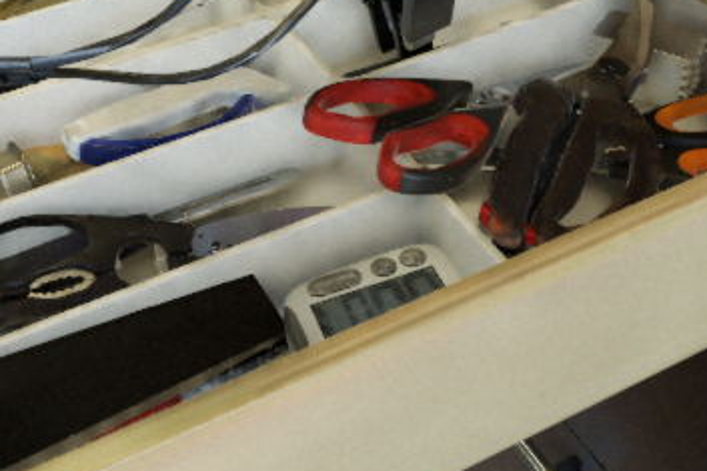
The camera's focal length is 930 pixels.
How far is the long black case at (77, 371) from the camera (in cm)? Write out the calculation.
Physical size ≈ 4.1 cm
Edge pixels: (61, 337), (101, 422)
Size in the image = √((101 - 61)² + (422 - 337)²) = 94 px
Depth = focal length · physical size / size in the image = 930 · 4.1 / 94 = 40.6 cm
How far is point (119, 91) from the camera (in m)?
0.575
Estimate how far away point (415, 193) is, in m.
0.438
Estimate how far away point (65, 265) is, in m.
0.463
